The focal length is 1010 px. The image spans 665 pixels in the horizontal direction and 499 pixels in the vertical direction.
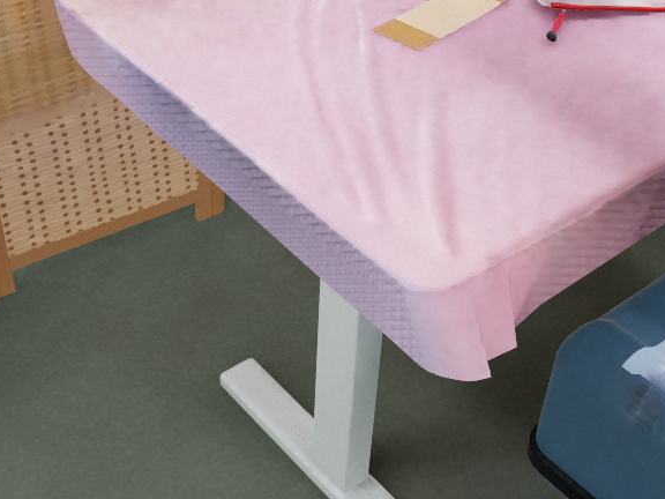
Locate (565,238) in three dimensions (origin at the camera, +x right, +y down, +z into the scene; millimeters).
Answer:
(214, -10, 926)

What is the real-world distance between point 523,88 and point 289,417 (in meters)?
0.753

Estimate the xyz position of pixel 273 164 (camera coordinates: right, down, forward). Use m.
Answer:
(-0.057, -0.081, 0.965)

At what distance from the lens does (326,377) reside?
141.5cm

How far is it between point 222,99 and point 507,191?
0.313 meters

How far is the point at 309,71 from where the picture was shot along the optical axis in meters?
1.101

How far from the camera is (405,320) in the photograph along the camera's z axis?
87.1 centimetres

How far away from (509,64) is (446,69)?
0.075 m

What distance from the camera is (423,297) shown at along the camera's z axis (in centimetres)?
84.6

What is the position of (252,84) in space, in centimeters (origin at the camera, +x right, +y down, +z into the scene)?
(-8.5, -17.5, 107.4)

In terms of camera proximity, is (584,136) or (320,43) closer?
(584,136)

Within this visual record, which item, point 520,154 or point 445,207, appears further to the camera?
point 520,154

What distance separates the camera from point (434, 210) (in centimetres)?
92.0

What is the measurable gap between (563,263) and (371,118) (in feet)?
0.809

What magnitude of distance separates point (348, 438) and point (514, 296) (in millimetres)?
593

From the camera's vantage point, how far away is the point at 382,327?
3.015ft

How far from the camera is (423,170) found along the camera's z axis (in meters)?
0.967

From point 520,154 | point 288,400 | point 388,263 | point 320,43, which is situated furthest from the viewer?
point 288,400

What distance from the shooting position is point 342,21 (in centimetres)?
119.1

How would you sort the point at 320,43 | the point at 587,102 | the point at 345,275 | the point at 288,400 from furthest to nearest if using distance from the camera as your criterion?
1. the point at 288,400
2. the point at 320,43
3. the point at 587,102
4. the point at 345,275

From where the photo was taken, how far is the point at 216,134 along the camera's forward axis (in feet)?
3.319

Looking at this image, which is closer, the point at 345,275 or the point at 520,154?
the point at 345,275

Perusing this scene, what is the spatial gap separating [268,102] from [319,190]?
15.8 centimetres
